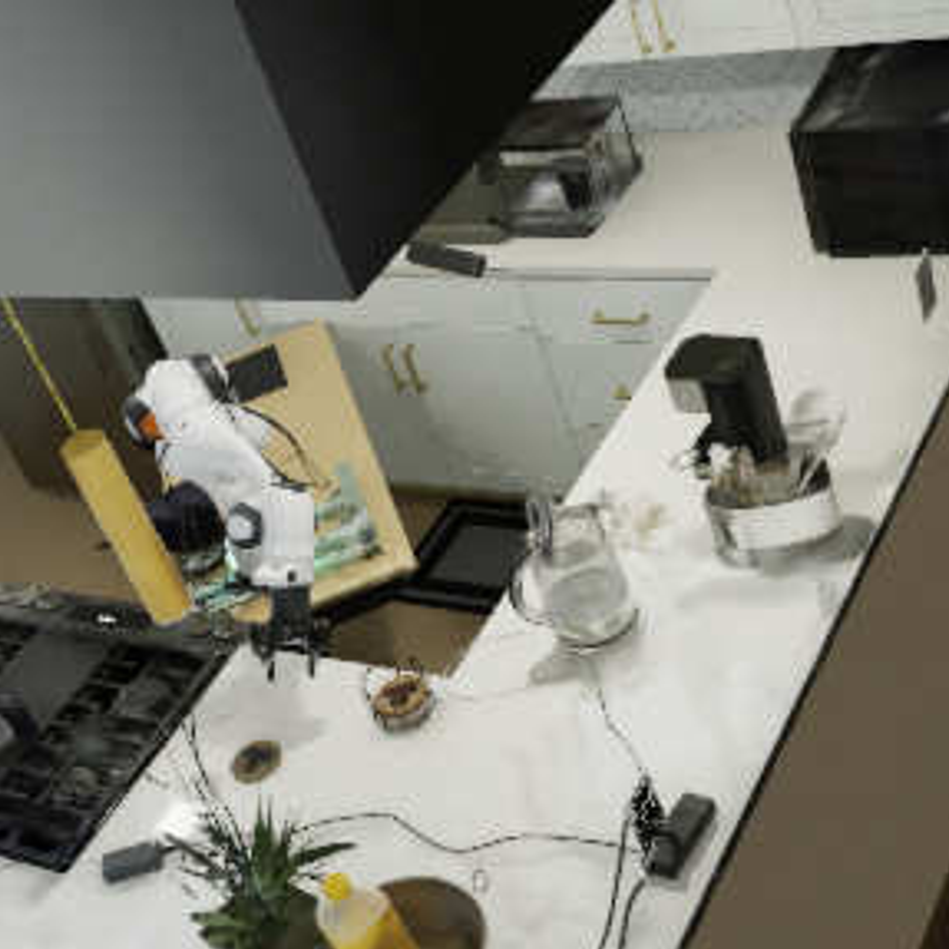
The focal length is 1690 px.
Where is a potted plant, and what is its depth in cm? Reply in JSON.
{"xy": [292, 910], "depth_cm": 257.4}
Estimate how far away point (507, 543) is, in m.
4.846
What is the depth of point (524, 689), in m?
3.005
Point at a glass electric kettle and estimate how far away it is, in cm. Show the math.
Pixel: (560, 553)
Edge pixels: (560, 637), (592, 506)
Apparent size = sqrt((592 - 560)**2 + (637 - 506)**2) = 135 px
Actual size ~ 24.8 cm
Depth = focal length * actual size / apparent size = 1690 * 24.8 / 135 = 310.5 cm
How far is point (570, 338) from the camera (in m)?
4.306
